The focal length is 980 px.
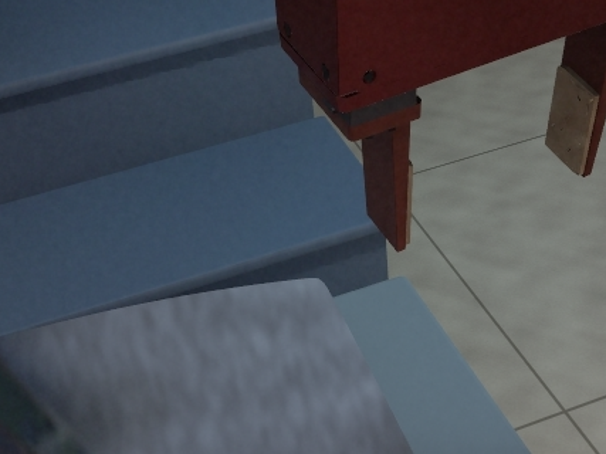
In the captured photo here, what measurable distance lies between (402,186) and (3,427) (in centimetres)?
34.6

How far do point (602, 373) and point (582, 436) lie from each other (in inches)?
4.67

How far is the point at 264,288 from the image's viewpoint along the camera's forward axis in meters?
0.644

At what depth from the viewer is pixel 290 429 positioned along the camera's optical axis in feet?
1.906

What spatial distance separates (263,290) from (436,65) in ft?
1.208

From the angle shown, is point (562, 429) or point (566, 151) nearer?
point (566, 151)

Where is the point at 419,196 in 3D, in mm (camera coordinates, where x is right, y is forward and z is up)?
(206, 1730, 54)

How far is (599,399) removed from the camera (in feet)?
4.353

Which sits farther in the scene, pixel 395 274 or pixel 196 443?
pixel 395 274

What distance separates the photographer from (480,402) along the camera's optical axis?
632 millimetres

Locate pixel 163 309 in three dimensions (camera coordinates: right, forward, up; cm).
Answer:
(-9.0, 63.3, -5.4)

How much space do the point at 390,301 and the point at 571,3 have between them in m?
0.432

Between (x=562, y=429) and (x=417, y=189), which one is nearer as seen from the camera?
(x=562, y=429)

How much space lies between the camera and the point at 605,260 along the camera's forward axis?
1548 millimetres

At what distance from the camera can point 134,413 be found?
0.587 metres

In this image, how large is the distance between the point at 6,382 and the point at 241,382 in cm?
14.3

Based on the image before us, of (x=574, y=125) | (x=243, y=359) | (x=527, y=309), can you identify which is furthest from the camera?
(x=527, y=309)

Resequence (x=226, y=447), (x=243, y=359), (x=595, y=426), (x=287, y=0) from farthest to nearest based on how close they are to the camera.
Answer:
(x=595, y=426) > (x=243, y=359) > (x=226, y=447) > (x=287, y=0)

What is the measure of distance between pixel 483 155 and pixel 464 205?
15.7 cm

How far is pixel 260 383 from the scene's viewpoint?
1.971 ft

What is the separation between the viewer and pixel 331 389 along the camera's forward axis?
0.597m

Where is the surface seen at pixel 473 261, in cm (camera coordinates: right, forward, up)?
(27.5, 157.7, -5.6)

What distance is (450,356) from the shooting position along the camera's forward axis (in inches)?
26.22
